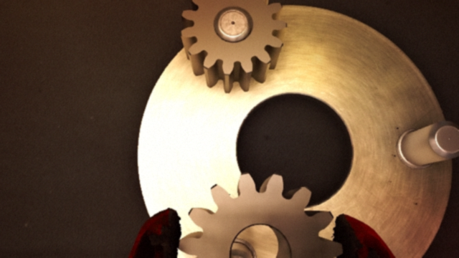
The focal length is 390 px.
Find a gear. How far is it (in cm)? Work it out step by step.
Location: (303, 236)
Endpoints: (188, 215), (332, 215)
Apparent span = 332 − 188 = 144 px
True span ≈ 3.7 cm
Distance from the camera = focal length × true span / apparent span = 390 × 3.7 / 144 = 10.0 cm
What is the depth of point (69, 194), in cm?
17.3
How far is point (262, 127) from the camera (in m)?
0.179
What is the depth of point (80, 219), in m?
0.171
